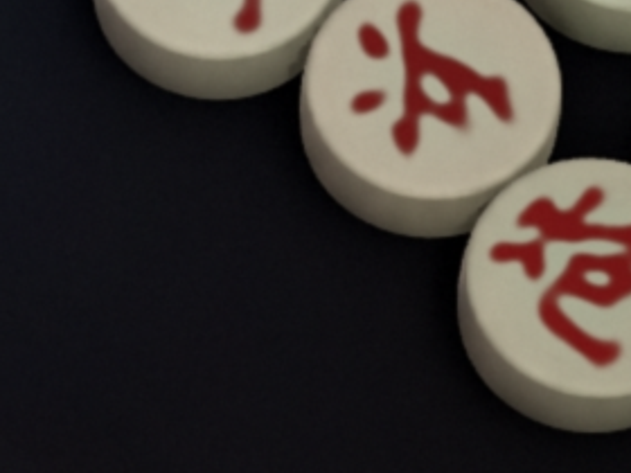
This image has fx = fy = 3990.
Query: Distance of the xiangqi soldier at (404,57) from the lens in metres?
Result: I'd estimate 0.409 meters.
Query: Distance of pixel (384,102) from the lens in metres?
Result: That's 0.406 meters.
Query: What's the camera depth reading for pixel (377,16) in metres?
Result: Approximately 0.411 meters.
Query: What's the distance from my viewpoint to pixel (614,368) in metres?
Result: Roughly 0.395 meters.
